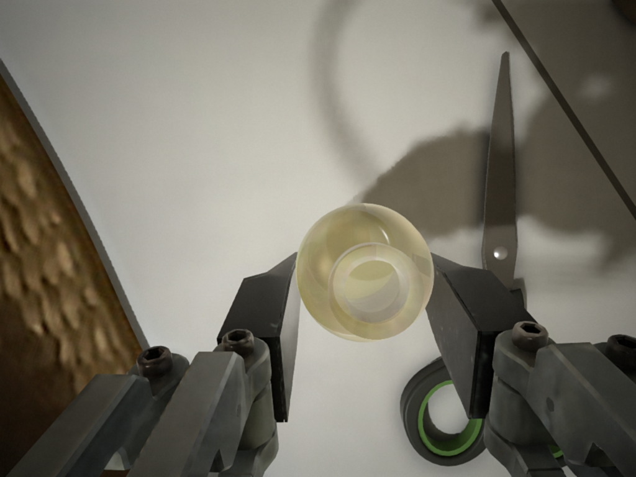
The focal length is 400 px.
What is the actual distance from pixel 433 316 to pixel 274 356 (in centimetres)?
4.9

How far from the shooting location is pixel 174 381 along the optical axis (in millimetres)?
63

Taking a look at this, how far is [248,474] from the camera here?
0.066m

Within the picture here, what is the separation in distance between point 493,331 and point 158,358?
58 millimetres

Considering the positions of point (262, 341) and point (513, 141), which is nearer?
point (262, 341)

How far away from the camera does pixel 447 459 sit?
6.79 inches

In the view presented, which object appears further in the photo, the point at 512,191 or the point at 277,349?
the point at 512,191

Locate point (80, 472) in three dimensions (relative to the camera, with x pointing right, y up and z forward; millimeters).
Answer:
(-25, -24, 42)

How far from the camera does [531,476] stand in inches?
2.49

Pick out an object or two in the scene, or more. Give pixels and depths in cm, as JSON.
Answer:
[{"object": "small yellow bottle", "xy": [343, 261], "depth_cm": 7.6}]

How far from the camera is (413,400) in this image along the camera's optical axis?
0.172 metres

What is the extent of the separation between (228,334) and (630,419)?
55mm

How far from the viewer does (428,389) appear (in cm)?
17.1

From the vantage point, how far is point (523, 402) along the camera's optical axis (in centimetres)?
6.5

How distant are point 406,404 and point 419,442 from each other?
1.7 cm

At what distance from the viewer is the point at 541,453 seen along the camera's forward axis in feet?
0.219

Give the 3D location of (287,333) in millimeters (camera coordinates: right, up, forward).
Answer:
(-7, -20, 87)

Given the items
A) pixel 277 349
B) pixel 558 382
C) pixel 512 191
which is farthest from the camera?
pixel 512 191
